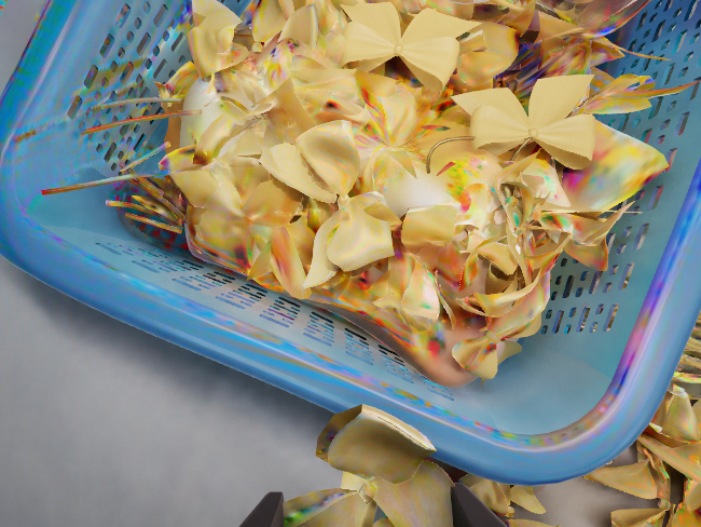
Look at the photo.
camera range to the yellow bow at pixel column 369, row 34 ... 7 inches
camera range to the pale gold folded decoration at pixel column 380, row 464 ... 4 inches
camera range to the surface at column 366, row 338 ... 8 inches
camera range to the surface at column 319, row 41 ... 7 inches
camera range to the surface at column 546, row 173 ... 7 inches
